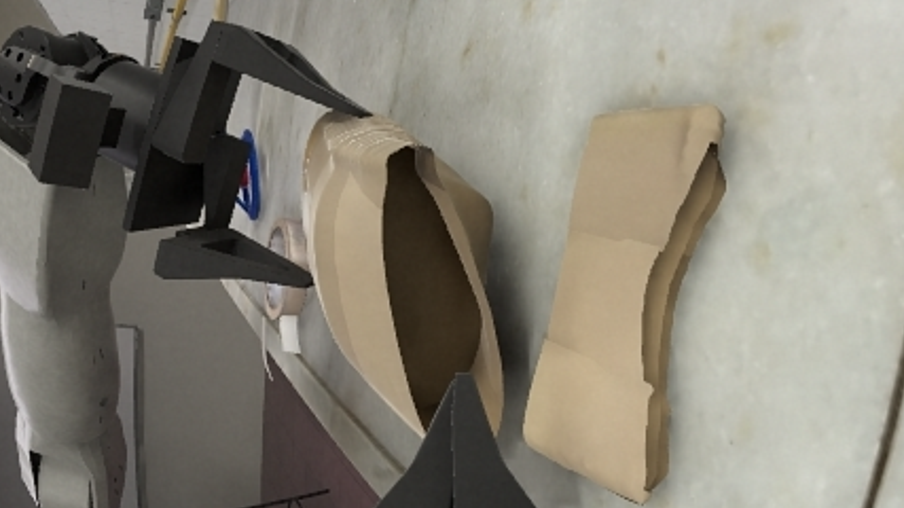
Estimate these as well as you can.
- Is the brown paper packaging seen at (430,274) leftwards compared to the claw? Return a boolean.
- true
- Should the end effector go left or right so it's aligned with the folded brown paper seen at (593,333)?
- right
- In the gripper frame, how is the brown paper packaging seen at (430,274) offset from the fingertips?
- 17 mm left; 51 mm down; 108 mm forward
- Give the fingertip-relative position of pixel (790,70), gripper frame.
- 93 mm right; 50 mm up; 70 mm forward
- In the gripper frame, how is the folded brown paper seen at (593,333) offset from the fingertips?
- 41 mm right; 39 mm down; 61 mm forward
